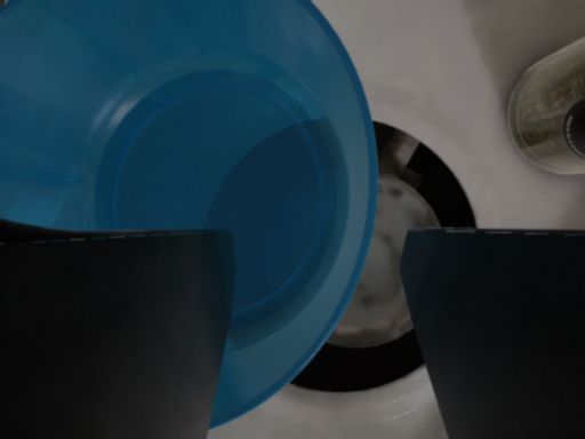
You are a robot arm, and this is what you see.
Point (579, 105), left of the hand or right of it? right
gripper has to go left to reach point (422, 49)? No
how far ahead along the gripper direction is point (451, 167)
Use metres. 0.067
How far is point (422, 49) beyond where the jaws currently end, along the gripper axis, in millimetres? 95
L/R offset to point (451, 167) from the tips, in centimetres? right 5.2
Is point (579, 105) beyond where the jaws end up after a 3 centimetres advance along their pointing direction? Yes
